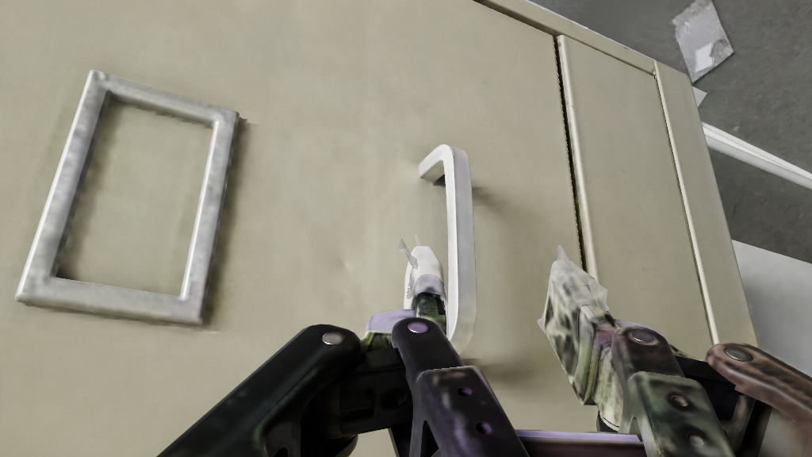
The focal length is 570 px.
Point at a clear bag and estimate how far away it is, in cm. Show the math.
Pixel: (699, 31)
Edges: (679, 47), (723, 29)
Size in pixels = sqrt((723 - 679)**2 + (47 - 29)**2) = 48 px
Actual size ~ 13.2 cm
Depth = focal length * actual size / size in pixels = 570 * 13.2 / 48 = 156.8 cm
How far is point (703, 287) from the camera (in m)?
0.329
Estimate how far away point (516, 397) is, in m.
0.245
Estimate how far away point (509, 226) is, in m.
0.281
